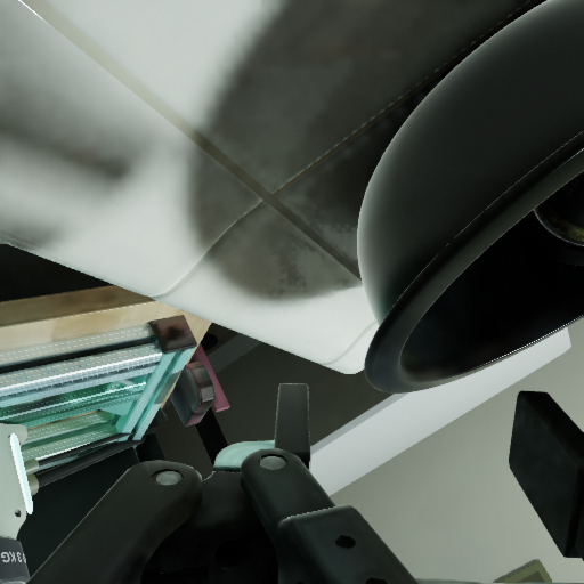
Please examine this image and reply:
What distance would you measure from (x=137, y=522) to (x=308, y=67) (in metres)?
0.11

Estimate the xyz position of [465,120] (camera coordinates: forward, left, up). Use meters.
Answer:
(0.165, -0.044, 0.043)

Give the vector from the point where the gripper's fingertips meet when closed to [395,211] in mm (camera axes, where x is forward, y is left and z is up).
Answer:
(13, 1, 55)

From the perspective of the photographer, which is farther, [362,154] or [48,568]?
[362,154]

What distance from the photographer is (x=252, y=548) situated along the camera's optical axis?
115mm

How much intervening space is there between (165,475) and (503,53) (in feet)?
0.43

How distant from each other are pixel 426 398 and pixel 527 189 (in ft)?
5.05

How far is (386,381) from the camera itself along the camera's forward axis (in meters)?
0.22

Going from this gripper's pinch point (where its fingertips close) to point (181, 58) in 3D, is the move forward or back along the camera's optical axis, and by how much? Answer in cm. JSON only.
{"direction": "back", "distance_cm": 2.9}

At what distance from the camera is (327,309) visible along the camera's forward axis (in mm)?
292

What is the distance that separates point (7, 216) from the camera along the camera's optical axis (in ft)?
0.48

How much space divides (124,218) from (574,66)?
11.6 cm

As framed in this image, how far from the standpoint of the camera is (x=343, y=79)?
0.17m

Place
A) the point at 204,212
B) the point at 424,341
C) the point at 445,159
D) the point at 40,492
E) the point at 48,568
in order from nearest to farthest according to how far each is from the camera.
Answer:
1. the point at 48,568
2. the point at 445,159
3. the point at 204,212
4. the point at 424,341
5. the point at 40,492

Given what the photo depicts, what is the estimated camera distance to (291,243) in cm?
22.9

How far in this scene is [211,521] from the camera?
0.11 metres

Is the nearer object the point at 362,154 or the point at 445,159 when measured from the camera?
the point at 445,159

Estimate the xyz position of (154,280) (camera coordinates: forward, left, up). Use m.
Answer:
(0.197, 0.041, 0.004)

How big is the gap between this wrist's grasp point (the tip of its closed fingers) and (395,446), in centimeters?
193.7

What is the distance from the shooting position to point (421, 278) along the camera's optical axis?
0.521ft

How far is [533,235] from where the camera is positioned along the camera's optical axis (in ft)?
0.85

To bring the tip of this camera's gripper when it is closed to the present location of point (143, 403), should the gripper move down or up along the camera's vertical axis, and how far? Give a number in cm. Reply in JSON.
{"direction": "down", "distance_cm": 9.1}

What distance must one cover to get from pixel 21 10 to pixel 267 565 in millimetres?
108

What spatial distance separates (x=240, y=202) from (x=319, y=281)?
8.0cm

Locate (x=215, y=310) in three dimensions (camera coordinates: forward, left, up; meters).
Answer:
(0.232, 0.027, -0.007)

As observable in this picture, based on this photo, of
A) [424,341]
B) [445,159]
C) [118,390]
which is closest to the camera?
[445,159]

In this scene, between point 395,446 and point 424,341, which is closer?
point 424,341
